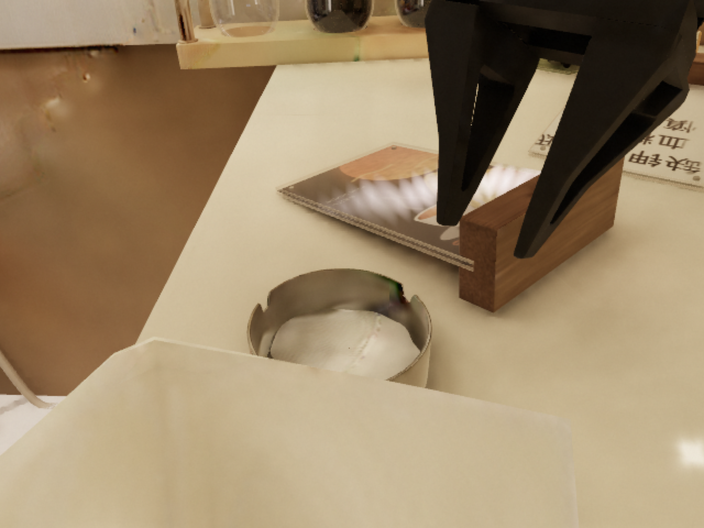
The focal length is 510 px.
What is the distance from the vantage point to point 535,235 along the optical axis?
0.596 feet

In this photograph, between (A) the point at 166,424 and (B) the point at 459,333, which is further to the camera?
(B) the point at 459,333

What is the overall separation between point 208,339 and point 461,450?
0.203m

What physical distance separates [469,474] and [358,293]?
0.610ft

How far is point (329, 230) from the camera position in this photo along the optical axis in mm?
352

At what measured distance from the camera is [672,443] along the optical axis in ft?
0.698

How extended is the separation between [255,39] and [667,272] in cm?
60.8

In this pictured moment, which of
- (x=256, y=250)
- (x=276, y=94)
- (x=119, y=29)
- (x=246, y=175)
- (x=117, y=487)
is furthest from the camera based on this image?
(x=119, y=29)

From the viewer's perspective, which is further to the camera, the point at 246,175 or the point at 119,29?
the point at 119,29

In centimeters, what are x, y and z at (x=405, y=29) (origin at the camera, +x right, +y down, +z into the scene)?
(7.5, -33.4, 73.6)

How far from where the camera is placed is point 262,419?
72 millimetres

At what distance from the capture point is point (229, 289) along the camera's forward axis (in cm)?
29.9

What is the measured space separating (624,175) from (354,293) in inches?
10.50

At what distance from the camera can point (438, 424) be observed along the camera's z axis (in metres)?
0.083

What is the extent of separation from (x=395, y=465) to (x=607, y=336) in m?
0.223

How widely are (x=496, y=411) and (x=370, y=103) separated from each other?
1.706 feet

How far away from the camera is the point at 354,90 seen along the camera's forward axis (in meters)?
0.611

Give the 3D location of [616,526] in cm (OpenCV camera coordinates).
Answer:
(9.2, 9.2, 18.5)

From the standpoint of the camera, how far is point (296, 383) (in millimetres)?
74

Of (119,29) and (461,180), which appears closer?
(461,180)

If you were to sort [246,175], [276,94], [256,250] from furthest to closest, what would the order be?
[276,94] > [246,175] > [256,250]

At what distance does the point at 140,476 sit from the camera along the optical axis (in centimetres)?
6.6

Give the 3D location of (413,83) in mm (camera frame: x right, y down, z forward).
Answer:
(74, -220, 630)
